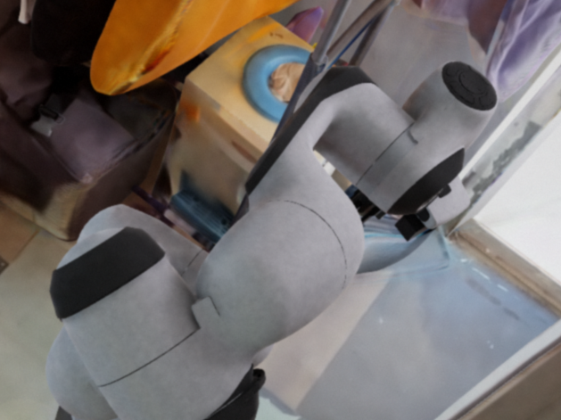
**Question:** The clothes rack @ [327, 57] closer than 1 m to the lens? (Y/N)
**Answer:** N.

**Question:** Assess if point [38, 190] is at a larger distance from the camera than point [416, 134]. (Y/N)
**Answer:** Y.

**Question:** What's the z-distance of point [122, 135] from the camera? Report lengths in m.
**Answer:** 1.86 m.

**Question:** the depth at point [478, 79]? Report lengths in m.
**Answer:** 1.16 m.

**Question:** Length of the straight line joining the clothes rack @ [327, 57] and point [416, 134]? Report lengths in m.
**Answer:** 0.53 m.

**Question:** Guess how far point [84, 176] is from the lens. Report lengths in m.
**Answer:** 1.82 m.

